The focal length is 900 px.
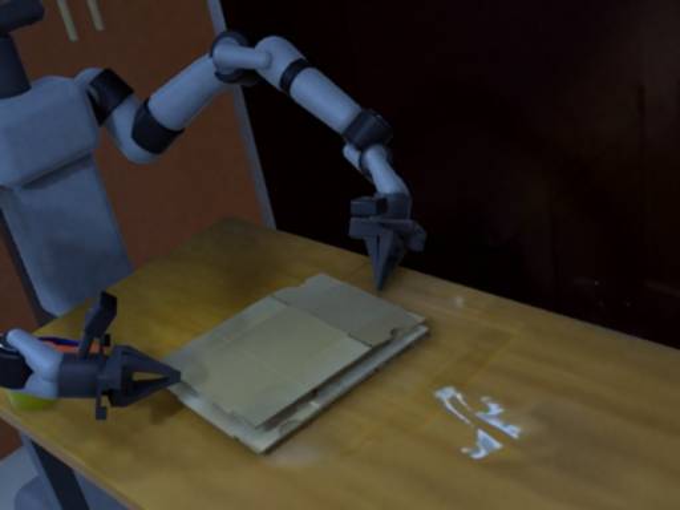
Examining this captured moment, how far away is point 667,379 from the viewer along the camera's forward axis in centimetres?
105.4

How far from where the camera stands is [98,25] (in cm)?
228.6

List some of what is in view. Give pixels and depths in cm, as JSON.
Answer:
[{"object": "cardboard box", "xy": [270, 334], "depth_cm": 123.4}]

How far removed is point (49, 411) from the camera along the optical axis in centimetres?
123.1

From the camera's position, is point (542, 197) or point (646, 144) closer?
point (646, 144)

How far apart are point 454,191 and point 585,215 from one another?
0.40m

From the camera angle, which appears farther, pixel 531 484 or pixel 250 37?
pixel 250 37

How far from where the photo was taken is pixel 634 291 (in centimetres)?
223.0

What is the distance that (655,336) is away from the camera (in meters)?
2.25

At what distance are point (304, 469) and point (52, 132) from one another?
2.561 feet

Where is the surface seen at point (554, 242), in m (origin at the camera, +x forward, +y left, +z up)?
(2.331, -0.557, 0.033)

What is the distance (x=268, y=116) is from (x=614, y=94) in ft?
3.38

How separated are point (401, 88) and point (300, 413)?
1.49 metres

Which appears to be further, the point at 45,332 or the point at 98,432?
the point at 45,332

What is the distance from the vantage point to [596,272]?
2281mm

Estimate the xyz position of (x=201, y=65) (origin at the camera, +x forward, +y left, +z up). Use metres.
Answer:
(1.534, 0.237, 0.324)

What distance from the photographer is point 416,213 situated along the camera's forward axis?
2.63 meters

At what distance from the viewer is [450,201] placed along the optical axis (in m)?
2.51
